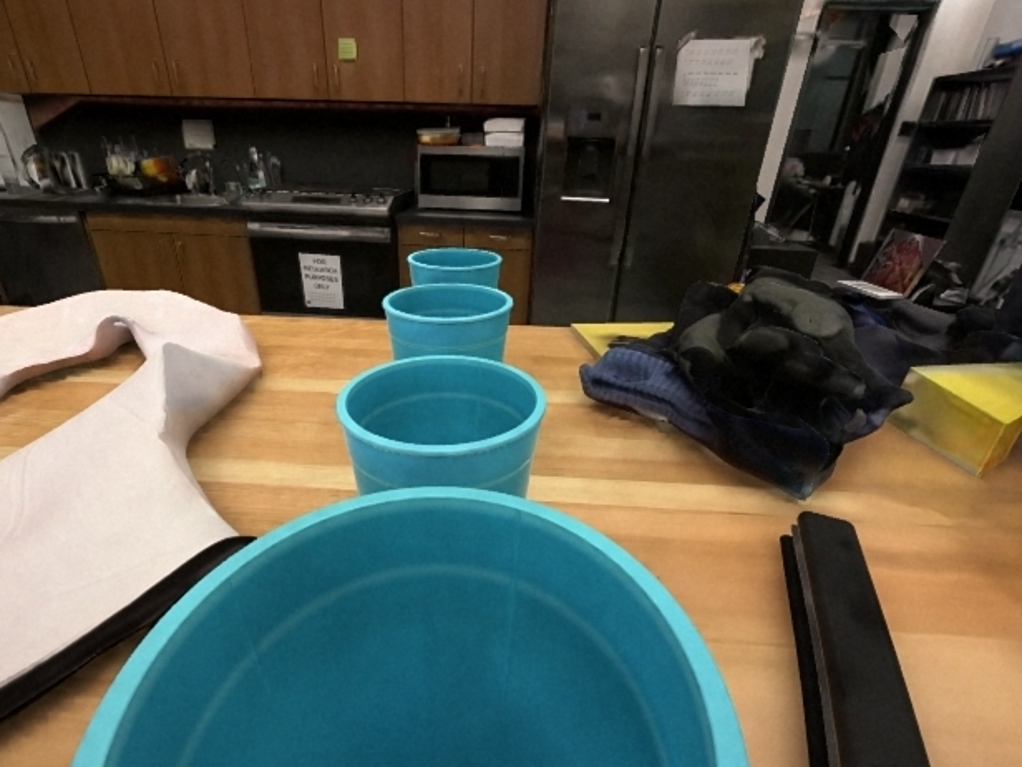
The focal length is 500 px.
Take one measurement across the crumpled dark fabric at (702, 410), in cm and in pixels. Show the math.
True size ≈ 17.5 cm
Endpoints: (599, 360), (821, 468)
Size in pixels = √((821 − 599)² + (468 − 360)²) = 247 px
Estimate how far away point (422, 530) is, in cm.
9.6
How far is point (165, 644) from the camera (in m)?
0.066
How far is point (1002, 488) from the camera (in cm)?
32.9
